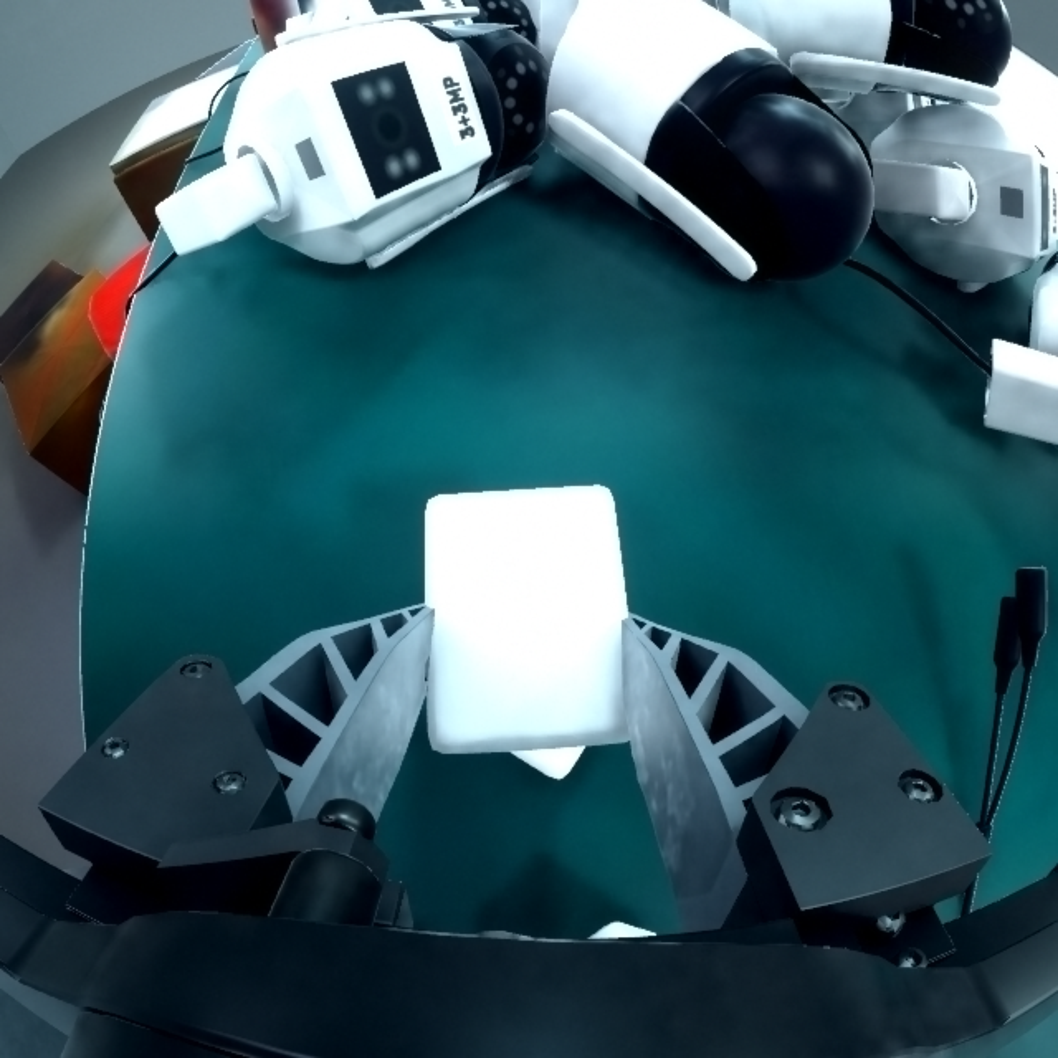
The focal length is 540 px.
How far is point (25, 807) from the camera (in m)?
0.746
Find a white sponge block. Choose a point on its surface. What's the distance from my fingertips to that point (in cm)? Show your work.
Where the fingertips would meet: at (527, 612), depth ≈ 12.1 cm
White sponge block: at (496, 688), depth ≈ 10.2 cm
Ahead = object depth - fingertip depth = 10.2 - 12.1 = -1.9 cm
Right of the fingertips ≈ -0.6 cm
Down from the fingertips ≈ 1.3 cm
Distance = √(ahead² + right² + down²) = √((-1.9)² + (-0.6)² + 1.3²) = 2.4 cm
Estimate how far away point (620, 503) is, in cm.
19.4
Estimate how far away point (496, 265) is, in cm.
24.3
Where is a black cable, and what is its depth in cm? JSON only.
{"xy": [1024, 624], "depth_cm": 13.1}
